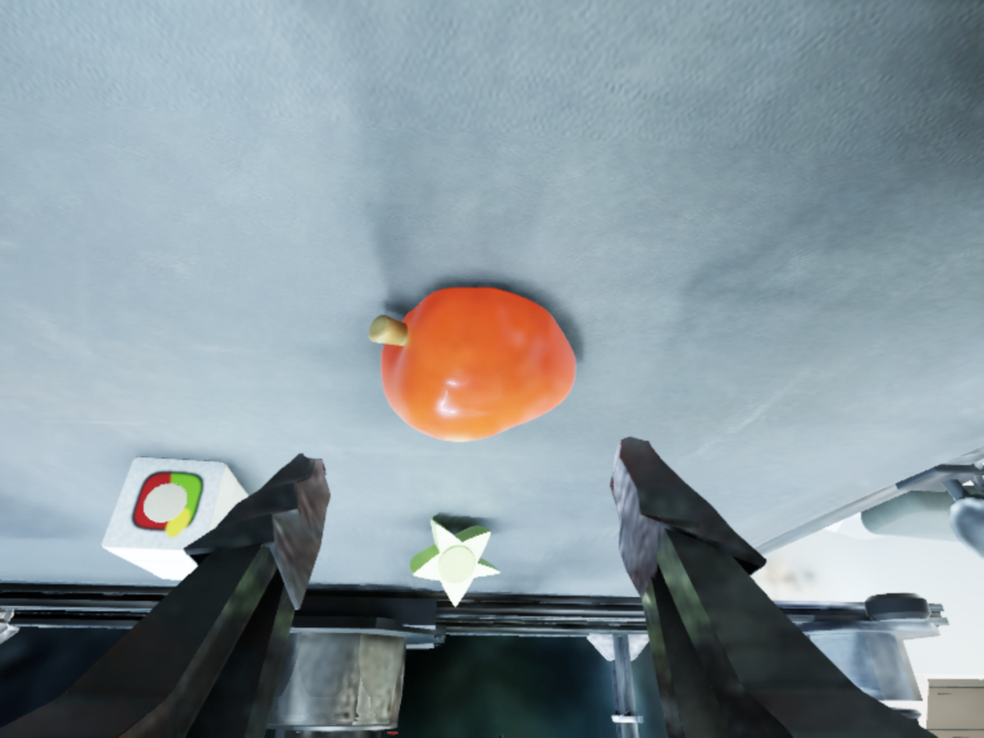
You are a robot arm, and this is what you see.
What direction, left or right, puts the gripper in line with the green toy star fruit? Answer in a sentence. I'm going with left.
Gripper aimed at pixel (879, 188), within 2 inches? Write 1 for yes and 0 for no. 0
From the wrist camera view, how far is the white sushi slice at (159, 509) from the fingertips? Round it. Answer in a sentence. It measures 6 inches.
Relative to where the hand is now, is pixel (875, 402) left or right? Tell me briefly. From what I can see, right.
